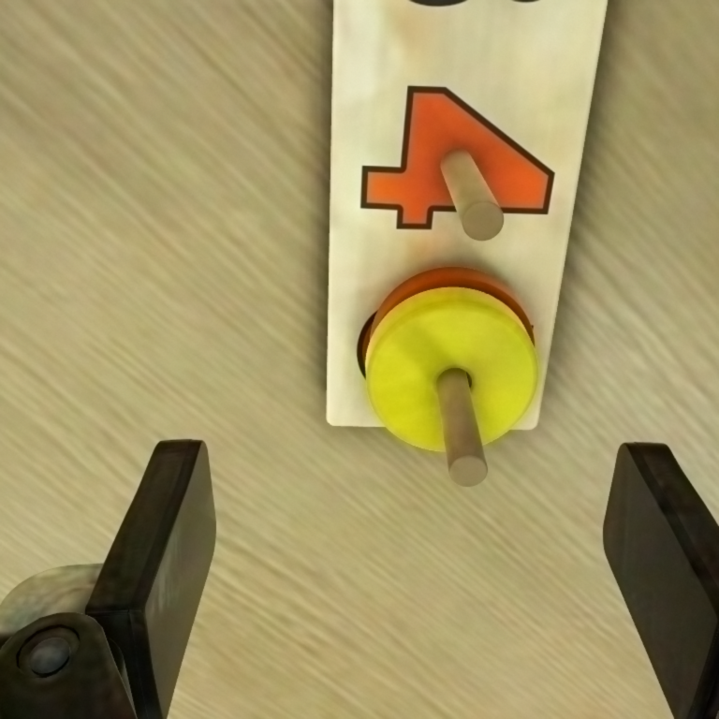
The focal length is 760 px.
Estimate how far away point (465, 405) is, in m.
0.15
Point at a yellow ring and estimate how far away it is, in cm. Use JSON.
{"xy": [466, 321], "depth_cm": 15.4}
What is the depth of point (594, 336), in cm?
19.5
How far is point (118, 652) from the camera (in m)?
0.09
